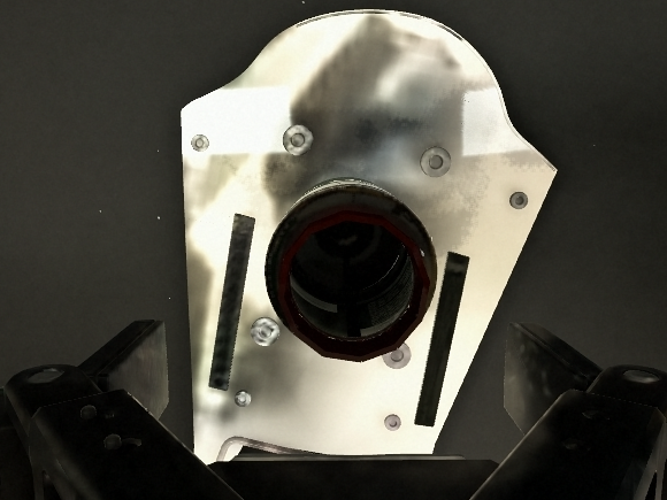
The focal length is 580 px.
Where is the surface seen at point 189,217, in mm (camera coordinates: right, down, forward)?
(-74, -16, 295)

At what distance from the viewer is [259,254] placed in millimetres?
299

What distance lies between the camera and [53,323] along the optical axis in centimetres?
32.8

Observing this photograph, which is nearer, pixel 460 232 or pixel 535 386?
pixel 535 386

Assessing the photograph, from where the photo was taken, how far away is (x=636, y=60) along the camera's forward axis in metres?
0.30

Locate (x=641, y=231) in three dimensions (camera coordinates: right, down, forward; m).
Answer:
(0.167, -0.010, 0.320)

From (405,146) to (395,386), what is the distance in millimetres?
126

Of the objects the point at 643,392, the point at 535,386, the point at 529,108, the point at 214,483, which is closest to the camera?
the point at 214,483

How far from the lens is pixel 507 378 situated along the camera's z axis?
13.6 cm

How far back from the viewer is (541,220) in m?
0.32

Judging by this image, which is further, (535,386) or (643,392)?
(535,386)

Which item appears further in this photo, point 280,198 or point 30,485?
point 280,198

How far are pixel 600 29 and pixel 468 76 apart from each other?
80 millimetres

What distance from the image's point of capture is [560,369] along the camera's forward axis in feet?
0.35

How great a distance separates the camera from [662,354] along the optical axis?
331mm

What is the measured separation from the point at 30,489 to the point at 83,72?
26.9 cm

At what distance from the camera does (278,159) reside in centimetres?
29.1

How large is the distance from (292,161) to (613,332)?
0.20 meters

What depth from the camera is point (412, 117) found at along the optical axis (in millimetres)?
288

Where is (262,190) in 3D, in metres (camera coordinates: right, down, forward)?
(-0.036, -0.030, 0.293)

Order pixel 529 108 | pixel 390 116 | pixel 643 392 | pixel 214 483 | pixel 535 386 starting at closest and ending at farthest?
pixel 214 483 < pixel 643 392 < pixel 535 386 < pixel 390 116 < pixel 529 108

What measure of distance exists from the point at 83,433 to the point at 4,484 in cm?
3.5

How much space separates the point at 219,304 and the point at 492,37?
198mm
